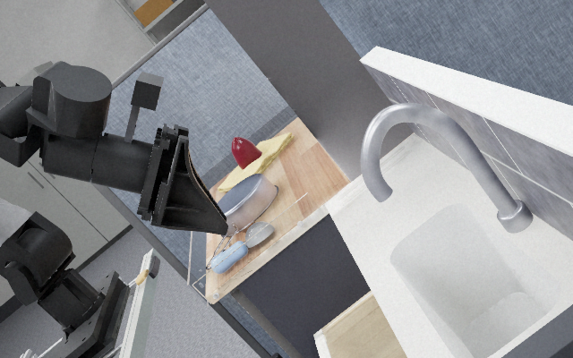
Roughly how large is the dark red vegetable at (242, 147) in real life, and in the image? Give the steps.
True span ≈ 4.6 cm
Endpoints: (234, 137), (252, 161)
Span in pixels = √((252 − 234)² + (161 − 137)²) = 30 px
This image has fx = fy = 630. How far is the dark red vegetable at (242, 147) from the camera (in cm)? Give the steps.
Distance = focal length × true span / span in pixels = 630 × 4.6 / 30 = 96.6 cm
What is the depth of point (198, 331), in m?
2.225
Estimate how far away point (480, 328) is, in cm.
51.7
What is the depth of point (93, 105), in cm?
60.5
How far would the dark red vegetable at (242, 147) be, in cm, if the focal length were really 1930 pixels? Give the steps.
Distance = focal length × true span / span in pixels = 1930 × 4.6 / 30 = 295.9 cm
